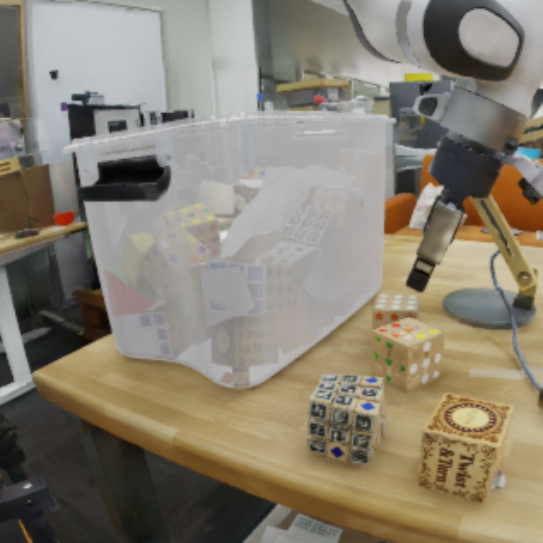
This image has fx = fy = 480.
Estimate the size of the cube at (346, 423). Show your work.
Real span ~ 7.4 cm
Edges: (344, 460), (351, 375)
Span in pixels = sqrt((351 - 344)**2 + (460 - 375)**2) = 85 px
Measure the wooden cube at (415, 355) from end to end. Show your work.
Real span ~ 7.7 cm
Edges: (372, 355), (442, 355)
Span in pixels = 442 - 372 = 70 px
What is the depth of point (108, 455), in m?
0.655
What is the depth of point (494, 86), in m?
0.409
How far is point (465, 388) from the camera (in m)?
0.486
